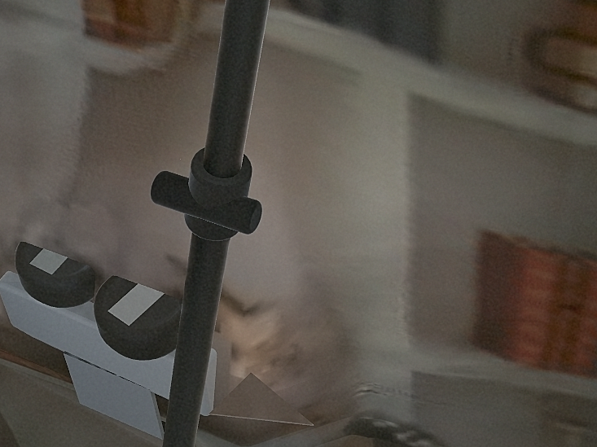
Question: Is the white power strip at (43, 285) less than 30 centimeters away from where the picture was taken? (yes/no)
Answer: No

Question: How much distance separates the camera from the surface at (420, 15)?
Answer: 50.4 centimeters

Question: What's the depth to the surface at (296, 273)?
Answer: 65.7 centimeters

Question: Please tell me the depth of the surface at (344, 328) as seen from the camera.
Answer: 68.4 centimeters

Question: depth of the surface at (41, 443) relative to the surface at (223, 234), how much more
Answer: 42.4 centimeters

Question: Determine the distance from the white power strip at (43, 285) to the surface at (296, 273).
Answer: 14.4 centimeters

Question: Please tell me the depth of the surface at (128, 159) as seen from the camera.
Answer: 64.6 centimeters

